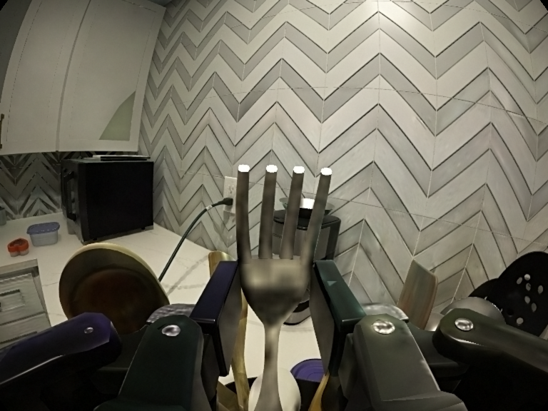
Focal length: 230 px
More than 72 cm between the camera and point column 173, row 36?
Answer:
yes
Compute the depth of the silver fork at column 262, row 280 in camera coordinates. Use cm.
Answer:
It's roughly 8.1 cm from the lens.
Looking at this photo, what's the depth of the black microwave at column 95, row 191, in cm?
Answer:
It's roughly 71.4 cm from the lens.
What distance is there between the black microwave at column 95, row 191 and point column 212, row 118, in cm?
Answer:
Looks like 54.6 cm.
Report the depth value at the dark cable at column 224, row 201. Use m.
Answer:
0.744 m or so.
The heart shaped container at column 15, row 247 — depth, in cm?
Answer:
The camera is 45.4 cm from the heart shaped container at column 15, row 247.
